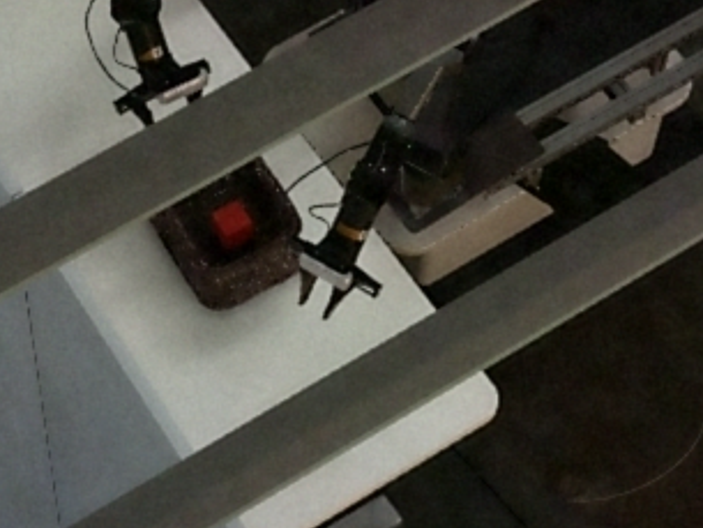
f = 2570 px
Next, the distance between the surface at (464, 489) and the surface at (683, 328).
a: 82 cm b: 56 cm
b: 56 cm
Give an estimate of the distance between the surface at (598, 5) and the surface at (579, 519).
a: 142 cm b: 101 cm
b: 101 cm
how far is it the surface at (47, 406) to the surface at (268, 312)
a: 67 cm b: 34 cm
a: 67 cm
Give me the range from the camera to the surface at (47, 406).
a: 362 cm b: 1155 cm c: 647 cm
a: 362 cm
